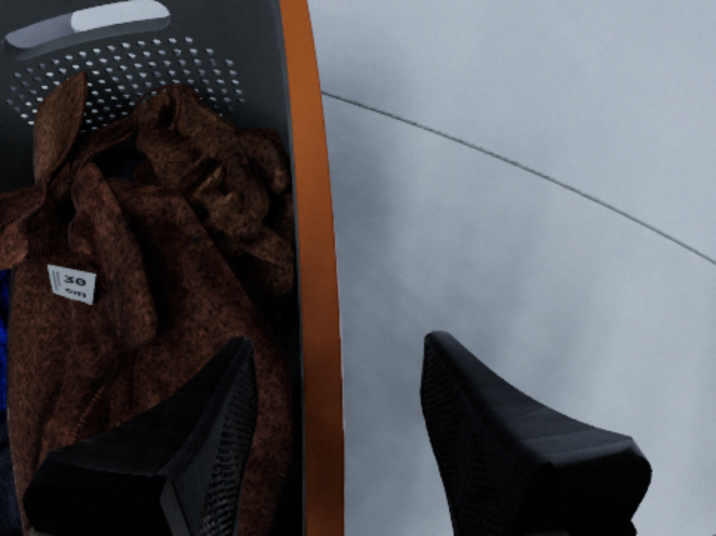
larger camera distance point (507, 363) or point (61, 187) ... Point (507, 363)
real distance point (316, 468) to point (507, 363) ... 23 cm
point (48, 230)/point (326, 530) closer to camera ... Point (326, 530)
point (186, 80) z-depth ... 27 cm
point (135, 436) depth estimate ... 7 cm
